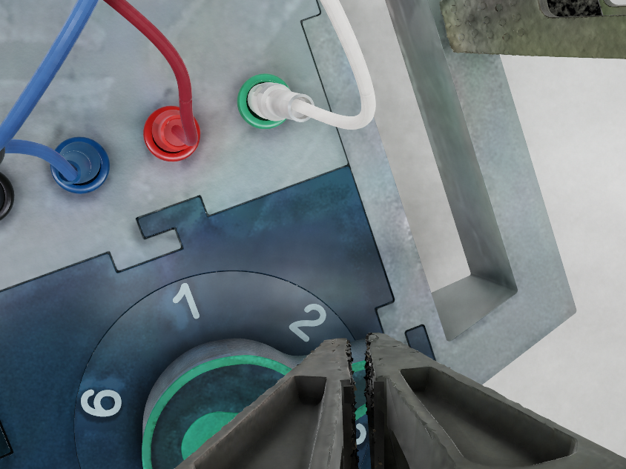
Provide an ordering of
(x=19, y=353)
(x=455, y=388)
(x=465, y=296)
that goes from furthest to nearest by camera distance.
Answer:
(x=465, y=296), (x=19, y=353), (x=455, y=388)

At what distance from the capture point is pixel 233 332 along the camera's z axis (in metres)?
0.21

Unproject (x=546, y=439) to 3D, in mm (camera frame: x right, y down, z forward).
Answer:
(26, 23, 96)

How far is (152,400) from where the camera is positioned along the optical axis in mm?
196

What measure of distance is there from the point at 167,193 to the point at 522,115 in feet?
0.51

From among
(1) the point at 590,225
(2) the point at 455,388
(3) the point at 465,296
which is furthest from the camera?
(1) the point at 590,225

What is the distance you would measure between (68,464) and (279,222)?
77mm

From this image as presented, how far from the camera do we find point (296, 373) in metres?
0.12

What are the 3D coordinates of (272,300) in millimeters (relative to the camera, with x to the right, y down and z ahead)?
(-10, 16, 211)

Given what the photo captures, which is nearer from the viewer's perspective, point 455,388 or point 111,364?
point 455,388

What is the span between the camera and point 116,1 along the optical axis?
12.7 centimetres

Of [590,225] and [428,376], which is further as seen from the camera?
[590,225]

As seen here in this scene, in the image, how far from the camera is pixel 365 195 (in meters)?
0.21

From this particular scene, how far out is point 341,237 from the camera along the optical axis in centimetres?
21.4

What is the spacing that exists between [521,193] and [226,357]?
0.09m

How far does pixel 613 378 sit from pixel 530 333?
0.375 feet

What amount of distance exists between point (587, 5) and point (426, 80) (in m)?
0.05

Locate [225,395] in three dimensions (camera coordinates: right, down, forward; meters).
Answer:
(-0.020, 0.036, 0.190)

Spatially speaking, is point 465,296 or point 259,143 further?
point 465,296

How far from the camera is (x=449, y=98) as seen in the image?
0.22m

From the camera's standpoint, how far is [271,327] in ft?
0.69

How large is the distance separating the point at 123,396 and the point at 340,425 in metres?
0.11

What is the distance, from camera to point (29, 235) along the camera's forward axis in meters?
0.20
